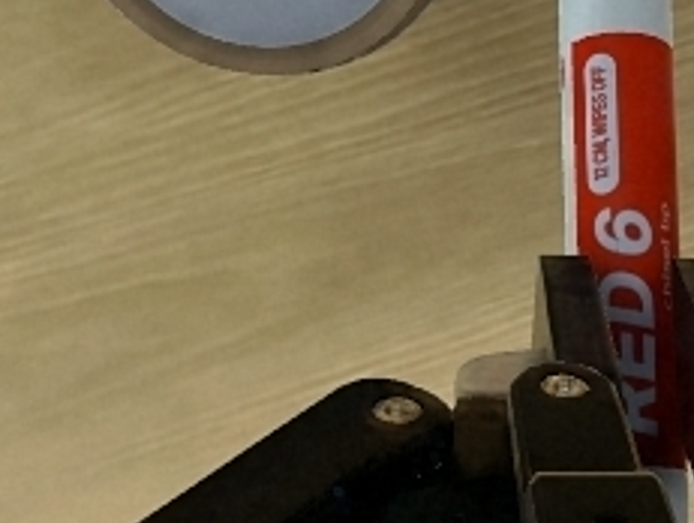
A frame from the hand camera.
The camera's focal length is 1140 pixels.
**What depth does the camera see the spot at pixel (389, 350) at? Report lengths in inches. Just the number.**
17.8

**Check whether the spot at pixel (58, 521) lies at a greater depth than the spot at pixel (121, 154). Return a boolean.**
true

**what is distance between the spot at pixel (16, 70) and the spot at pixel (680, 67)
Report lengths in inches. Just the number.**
8.6

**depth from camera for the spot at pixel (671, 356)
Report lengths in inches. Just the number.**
6.3

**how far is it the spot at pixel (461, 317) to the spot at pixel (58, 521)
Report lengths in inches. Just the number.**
8.7

